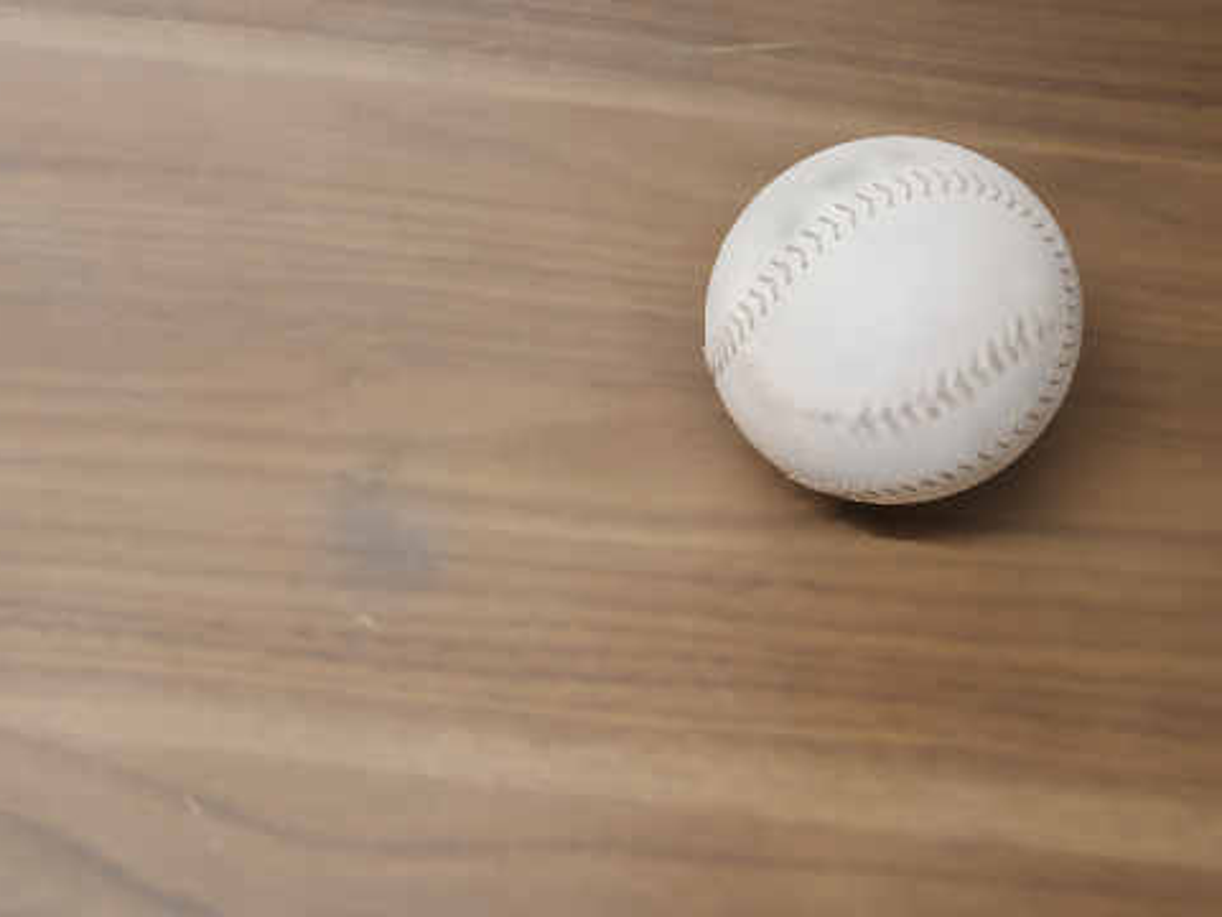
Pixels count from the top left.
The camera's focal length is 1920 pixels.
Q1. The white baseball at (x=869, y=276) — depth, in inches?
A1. The depth of the white baseball at (x=869, y=276) is 14.0 in.

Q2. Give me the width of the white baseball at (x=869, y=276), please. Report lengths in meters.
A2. For the white baseball at (x=869, y=276), the width is 0.071 m.

